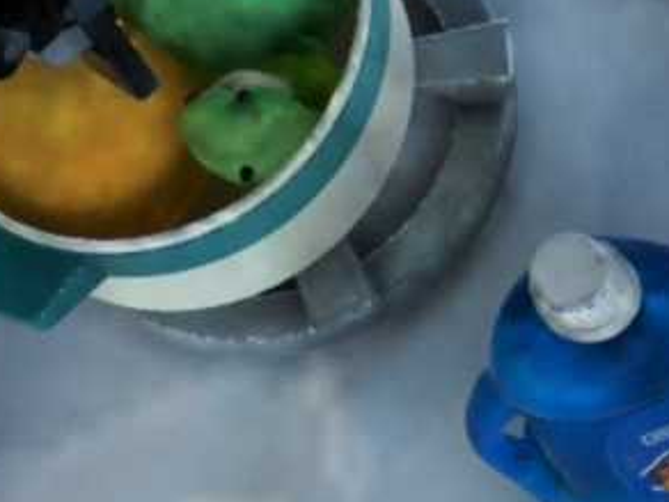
Tell me the distance between the green plush toy at x=250, y=129 and pixel x=342, y=356. Report lengths in millimetres. -> 98 millimeters
what's the real distance pixel x=191, y=363 to pixel x=285, y=95
Report lengths in millimetres. -> 99 millimeters
Pixel x=374, y=40 to pixel x=195, y=349, how far, in millimetres? -> 116 millimeters
What's the camera depth reading for the green plush toy at x=250, y=129, in millimetres? -> 1158 millimeters
